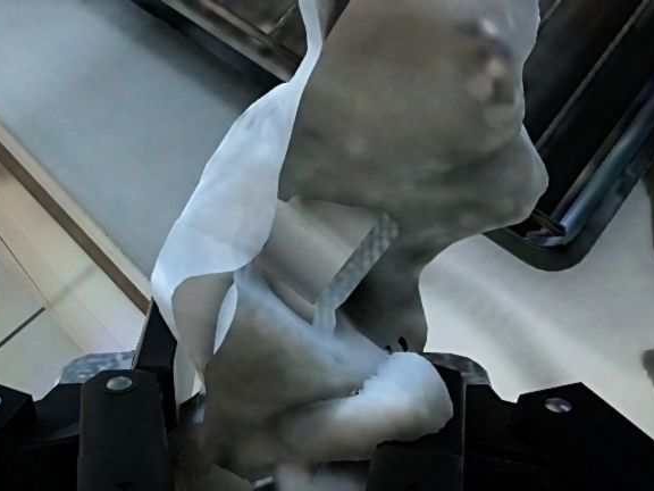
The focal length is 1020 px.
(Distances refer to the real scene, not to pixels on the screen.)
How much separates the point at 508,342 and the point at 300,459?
178mm

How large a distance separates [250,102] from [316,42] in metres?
0.20

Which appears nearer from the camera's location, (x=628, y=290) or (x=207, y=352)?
(x=207, y=352)

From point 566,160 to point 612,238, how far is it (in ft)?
0.10

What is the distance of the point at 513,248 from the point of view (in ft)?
0.99

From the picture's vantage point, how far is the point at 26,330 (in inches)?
50.37

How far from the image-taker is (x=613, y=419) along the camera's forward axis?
14.6 centimetres

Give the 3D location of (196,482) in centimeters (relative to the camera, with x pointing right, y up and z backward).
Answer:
(-1.9, -3.5, -15.2)

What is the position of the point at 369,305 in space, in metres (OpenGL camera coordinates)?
(0.007, -0.010, -0.171)

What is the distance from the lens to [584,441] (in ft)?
0.47

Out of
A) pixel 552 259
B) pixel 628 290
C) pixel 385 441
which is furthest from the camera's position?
pixel 628 290

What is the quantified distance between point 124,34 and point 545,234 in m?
0.16

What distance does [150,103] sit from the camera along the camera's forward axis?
34.9 cm

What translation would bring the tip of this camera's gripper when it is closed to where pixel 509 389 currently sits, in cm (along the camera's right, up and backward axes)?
(6.5, -3.1, -11.4)

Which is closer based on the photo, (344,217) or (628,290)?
(344,217)

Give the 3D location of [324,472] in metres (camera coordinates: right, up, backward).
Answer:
(0.000, -0.034, -0.152)

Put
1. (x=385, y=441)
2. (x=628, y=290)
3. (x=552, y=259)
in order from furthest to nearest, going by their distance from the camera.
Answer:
(x=628, y=290)
(x=552, y=259)
(x=385, y=441)

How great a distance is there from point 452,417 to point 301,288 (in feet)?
0.10

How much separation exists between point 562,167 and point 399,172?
20.1cm

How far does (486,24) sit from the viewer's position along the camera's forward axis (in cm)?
14.4

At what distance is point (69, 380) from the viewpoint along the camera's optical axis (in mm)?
162

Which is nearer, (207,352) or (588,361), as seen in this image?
(207,352)

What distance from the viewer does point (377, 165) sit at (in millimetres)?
151

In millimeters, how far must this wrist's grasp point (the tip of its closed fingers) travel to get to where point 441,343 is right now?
128

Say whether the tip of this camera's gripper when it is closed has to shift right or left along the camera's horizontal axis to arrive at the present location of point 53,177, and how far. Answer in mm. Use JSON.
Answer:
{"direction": "left", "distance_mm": 83}

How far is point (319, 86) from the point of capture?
0.15m

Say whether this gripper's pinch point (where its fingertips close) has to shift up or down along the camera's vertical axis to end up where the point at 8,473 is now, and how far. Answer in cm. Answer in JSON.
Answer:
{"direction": "down", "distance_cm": 2.0}
